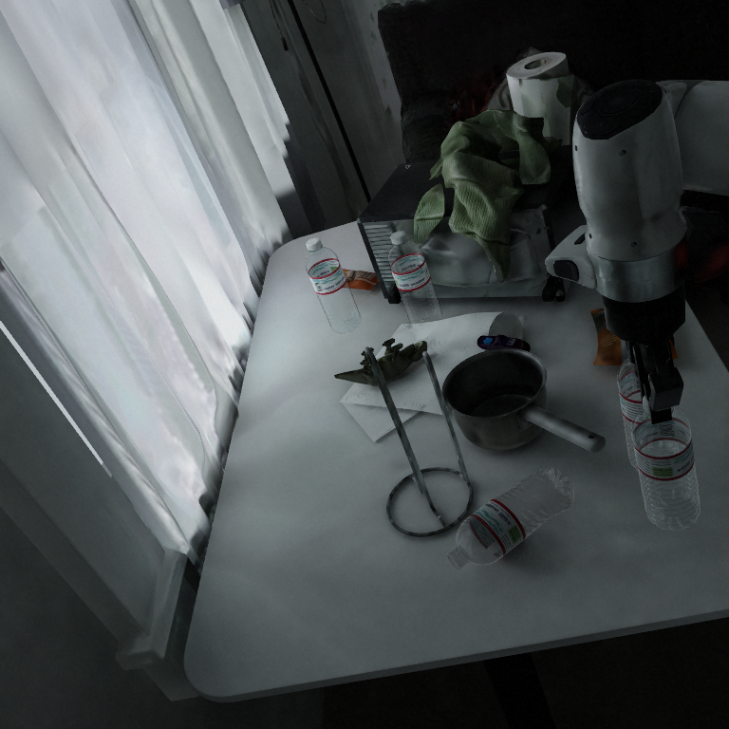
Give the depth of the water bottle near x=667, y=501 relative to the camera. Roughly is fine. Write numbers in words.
ninety centimetres
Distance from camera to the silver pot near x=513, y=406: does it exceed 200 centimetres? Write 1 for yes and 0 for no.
0
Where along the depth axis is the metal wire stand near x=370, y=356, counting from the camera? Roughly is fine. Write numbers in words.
ninety-four centimetres
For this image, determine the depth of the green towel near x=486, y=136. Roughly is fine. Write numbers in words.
one hundred thirty-three centimetres
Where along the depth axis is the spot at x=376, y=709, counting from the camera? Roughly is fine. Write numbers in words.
one hundred seventy centimetres
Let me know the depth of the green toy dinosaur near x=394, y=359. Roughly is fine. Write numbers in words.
one hundred thirty-one centimetres
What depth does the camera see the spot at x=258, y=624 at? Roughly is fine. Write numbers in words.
one hundred three centimetres
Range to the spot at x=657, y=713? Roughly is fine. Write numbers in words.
one hundred fifty-one centimetres
